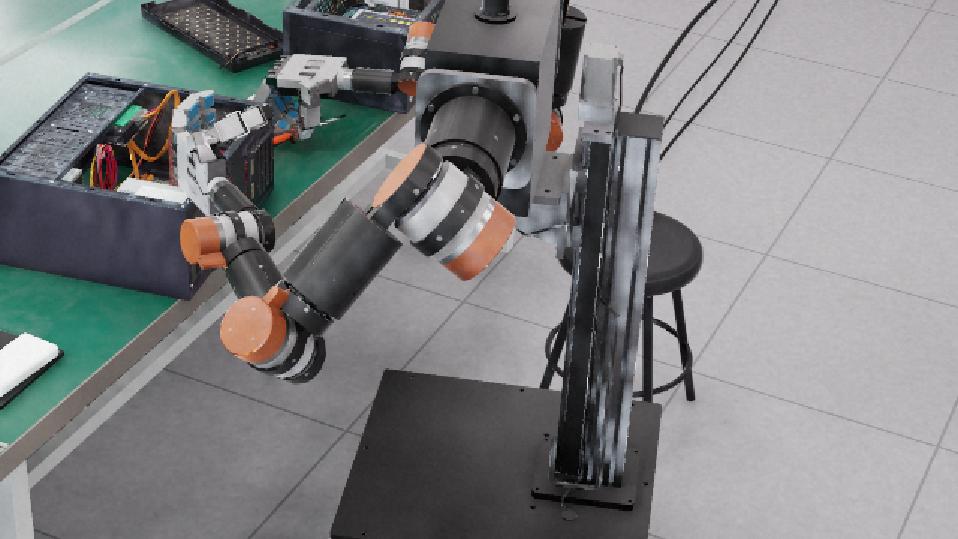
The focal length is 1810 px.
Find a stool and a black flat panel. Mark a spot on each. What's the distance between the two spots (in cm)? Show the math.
Stool: pixel (672, 271), depth ≈ 381.4 cm
Black flat panel: pixel (5, 399), depth ≈ 283.8 cm
Gap in the image plane ≈ 116.9 cm
Depth gap = 381.4 − 283.8 = 97.6 cm
Total distance = √(gap in the image plane² + depth gap²) = √(116.9² + 97.6²) = 152.3 cm
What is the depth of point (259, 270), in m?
2.692
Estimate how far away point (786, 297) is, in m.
4.611
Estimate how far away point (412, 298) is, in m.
4.523
